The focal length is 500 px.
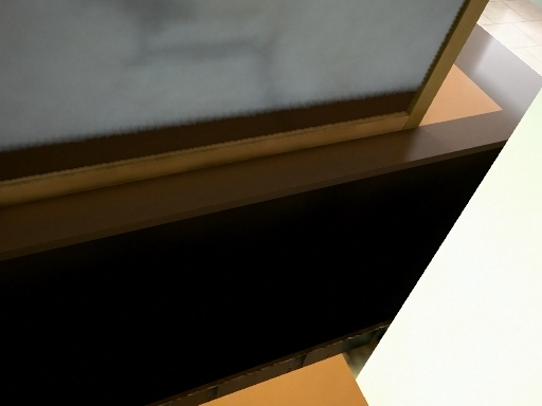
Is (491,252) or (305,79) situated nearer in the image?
(305,79)

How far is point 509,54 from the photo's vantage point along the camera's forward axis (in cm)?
132.8

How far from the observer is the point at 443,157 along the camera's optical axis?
102.3cm

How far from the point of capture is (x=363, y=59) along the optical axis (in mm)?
839

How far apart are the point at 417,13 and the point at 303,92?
0.219 metres

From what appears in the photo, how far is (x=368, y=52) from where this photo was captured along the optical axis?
830 millimetres

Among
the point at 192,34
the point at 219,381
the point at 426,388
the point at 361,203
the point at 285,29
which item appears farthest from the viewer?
the point at 219,381

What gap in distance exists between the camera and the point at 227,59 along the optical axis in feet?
2.393

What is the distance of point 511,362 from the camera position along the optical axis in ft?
3.099

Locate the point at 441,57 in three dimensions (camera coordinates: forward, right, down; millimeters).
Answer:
(902, 308, -262)

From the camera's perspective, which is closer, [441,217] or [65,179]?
[65,179]

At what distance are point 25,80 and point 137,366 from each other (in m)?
0.782

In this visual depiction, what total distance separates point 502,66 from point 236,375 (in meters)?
1.158

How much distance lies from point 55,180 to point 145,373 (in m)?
0.649

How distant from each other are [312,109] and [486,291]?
0.485m

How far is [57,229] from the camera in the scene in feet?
2.525

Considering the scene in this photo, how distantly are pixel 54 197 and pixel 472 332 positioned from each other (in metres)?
0.841

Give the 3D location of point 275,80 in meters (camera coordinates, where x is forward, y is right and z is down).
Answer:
(0.802, 0.008, -0.196)

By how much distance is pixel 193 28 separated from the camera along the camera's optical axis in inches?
26.16

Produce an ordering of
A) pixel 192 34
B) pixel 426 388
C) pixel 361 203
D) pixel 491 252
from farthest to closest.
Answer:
pixel 426 388 > pixel 361 203 > pixel 491 252 > pixel 192 34

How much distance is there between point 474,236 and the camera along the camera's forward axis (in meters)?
0.964

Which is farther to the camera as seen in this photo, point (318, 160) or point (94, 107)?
point (318, 160)

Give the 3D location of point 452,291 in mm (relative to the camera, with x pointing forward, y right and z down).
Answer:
(1060, 384, 187)
